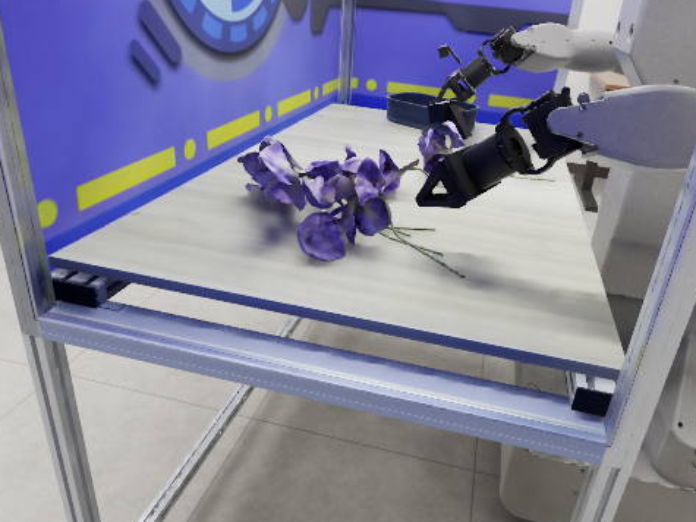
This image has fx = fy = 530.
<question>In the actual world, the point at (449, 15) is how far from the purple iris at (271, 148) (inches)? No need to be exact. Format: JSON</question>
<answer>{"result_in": 41}</answer>
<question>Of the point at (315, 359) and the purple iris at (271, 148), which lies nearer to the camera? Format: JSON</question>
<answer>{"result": "point at (315, 359)"}</answer>
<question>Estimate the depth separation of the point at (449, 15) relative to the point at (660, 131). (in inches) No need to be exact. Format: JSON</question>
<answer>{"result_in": 38}</answer>
